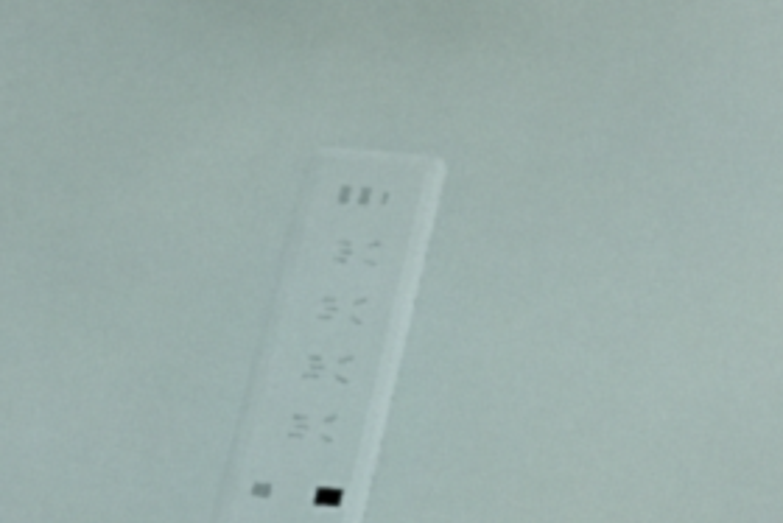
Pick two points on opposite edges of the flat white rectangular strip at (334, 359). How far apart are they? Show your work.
Actual span ≈ 7.4 cm
Edges: (257, 340), (396, 375)
Apparent span = sqrt((396 - 257)^2 + (375 - 340)^2) = 143 px
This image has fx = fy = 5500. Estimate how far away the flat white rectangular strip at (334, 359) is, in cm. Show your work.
Distance = focal length * actual span / apparent span = 5500 * 7.4 / 143 = 284.6 cm
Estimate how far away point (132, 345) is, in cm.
274.3
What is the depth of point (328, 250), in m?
2.790
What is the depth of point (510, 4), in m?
2.934
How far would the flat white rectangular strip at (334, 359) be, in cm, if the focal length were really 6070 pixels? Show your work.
Distance = focal length * actual span / apparent span = 6070 * 7.4 / 143 = 314.1 cm
